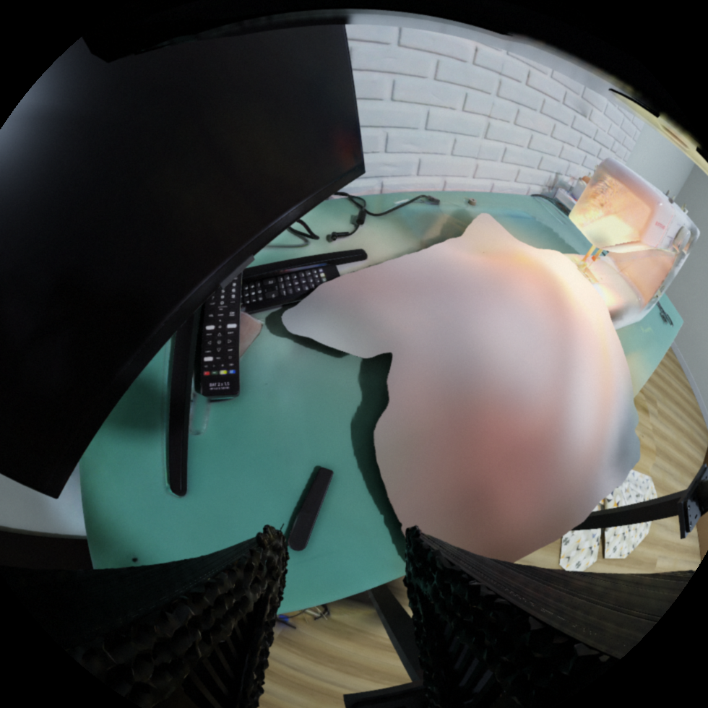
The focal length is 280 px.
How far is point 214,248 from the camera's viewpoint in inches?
8.49

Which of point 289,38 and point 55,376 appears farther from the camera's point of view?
point 289,38

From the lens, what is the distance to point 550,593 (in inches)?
0.82

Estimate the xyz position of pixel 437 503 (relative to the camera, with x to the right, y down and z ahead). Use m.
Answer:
(0.080, 0.142, 0.238)

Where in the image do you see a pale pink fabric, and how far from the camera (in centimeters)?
(522,369), 28.7 centimeters

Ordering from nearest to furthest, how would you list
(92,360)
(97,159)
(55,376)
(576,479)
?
(97,159)
(55,376)
(92,360)
(576,479)

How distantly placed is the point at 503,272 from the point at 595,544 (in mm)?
1371

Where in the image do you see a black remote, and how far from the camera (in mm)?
[219, 316], 307 mm

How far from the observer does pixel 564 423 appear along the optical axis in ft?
0.87

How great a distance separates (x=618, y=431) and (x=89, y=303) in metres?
0.58

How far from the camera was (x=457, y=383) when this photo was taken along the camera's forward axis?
28.7 cm

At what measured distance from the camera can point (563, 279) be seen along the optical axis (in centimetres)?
32.3

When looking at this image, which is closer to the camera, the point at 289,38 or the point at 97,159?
the point at 97,159

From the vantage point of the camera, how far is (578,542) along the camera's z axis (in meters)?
0.76

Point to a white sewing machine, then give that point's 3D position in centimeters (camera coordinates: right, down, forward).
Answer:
(652, 262), at (55.8, -16.7, 29.8)

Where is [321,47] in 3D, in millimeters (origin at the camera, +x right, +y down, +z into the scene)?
(-34, -349, 185)

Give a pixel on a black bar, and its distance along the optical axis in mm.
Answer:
[320,484], 253 mm

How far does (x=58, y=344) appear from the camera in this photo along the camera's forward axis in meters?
0.12

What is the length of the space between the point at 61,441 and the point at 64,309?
102 mm

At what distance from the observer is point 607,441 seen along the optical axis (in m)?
0.26

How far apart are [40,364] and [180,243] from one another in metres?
0.14
